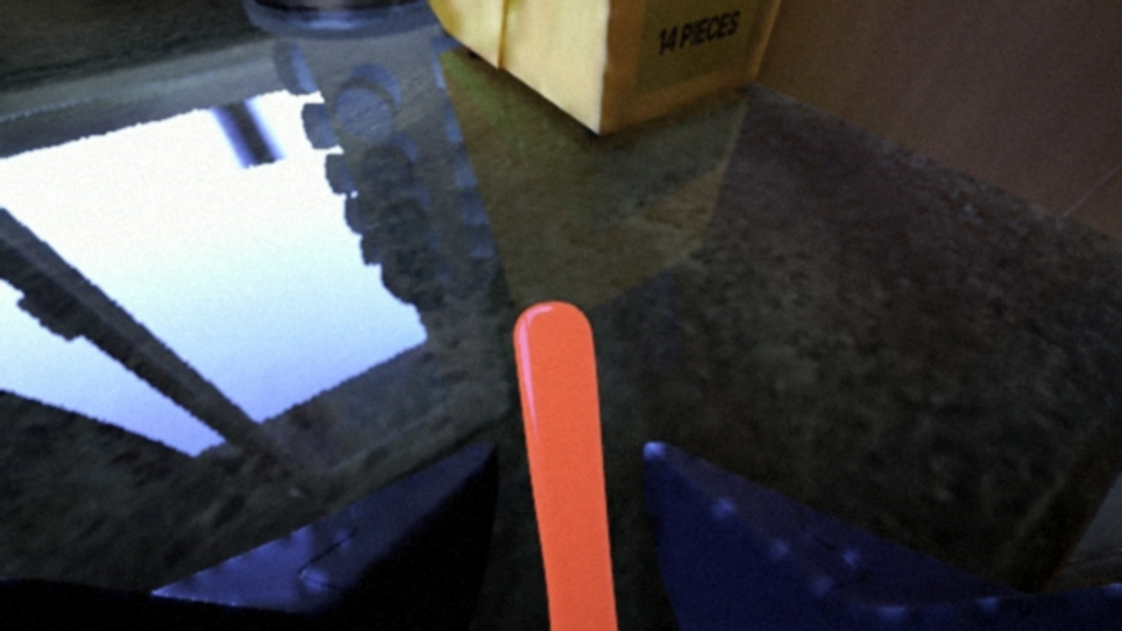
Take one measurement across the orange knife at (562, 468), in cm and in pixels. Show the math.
Physical span ≈ 1.7 cm
Edges: (531, 472), (602, 463)
Span in the image = sqrt((602 - 531)^2 + (472 - 463)^2) = 72 px
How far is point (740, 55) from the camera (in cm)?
21.3
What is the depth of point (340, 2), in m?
0.31
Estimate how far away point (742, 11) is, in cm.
19.5
